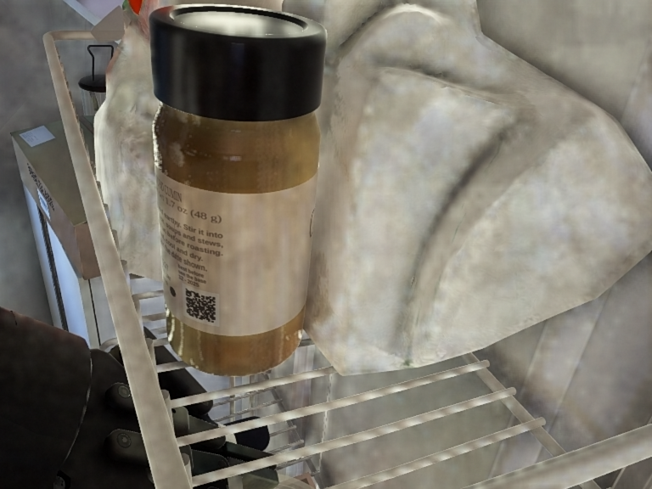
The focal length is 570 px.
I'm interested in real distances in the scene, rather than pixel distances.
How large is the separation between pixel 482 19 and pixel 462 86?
0.142 ft

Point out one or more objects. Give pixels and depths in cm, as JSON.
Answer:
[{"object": "spice jar", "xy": [224, 247], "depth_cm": 14.8}]

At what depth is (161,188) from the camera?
15.0 cm

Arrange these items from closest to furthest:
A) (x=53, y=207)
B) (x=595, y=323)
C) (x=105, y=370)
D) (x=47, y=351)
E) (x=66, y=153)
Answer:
(x=595, y=323) → (x=47, y=351) → (x=105, y=370) → (x=53, y=207) → (x=66, y=153)

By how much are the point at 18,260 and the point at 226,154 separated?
1.65m

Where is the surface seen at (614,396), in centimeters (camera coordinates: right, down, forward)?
(8.5, 4.5, 16.6)

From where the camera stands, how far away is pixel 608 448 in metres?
0.09

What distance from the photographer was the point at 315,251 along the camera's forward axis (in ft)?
0.60

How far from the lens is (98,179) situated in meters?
0.24

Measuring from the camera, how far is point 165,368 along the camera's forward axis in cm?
18.1

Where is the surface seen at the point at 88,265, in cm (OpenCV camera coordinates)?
(-41.4, 3.6, 98.7)

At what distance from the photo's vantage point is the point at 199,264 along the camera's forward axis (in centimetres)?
15.2

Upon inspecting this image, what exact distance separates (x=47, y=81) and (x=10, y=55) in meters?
0.10

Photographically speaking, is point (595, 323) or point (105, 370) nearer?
point (595, 323)

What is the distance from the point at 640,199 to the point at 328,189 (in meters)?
0.08

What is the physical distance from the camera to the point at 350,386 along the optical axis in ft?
1.06

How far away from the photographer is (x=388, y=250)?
16.6 cm

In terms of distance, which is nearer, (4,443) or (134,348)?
(134,348)
